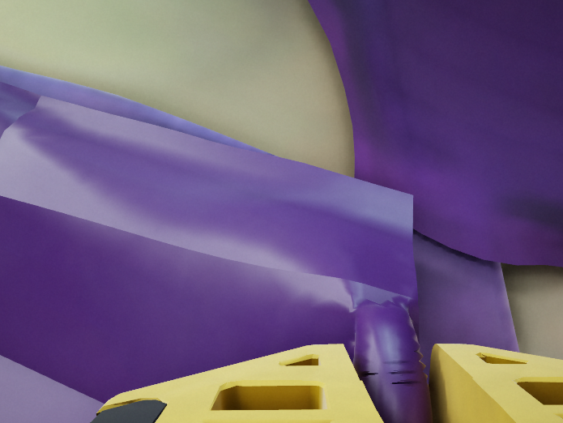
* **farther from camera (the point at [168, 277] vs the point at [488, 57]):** the point at [488, 57]
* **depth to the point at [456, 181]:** 15.1 cm
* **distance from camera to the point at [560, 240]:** 14.7 cm
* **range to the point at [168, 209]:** 13.1 cm
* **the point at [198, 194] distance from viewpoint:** 13.4 cm
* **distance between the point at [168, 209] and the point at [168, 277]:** 1.5 cm
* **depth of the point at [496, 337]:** 14.1 cm
